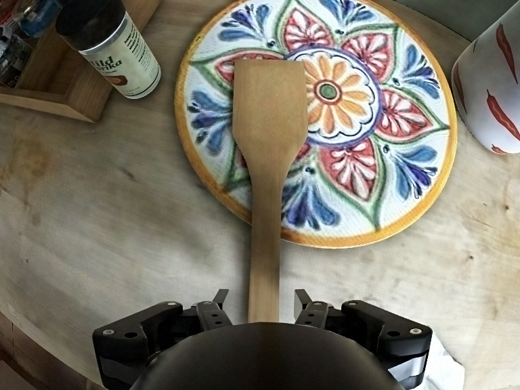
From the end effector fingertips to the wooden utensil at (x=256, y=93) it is 6.4 inches.
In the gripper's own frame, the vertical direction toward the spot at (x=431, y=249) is up.
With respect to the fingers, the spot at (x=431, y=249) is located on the right.
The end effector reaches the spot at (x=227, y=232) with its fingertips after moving 1.1 inches left, 1.9 inches up and 1.1 inches forward.
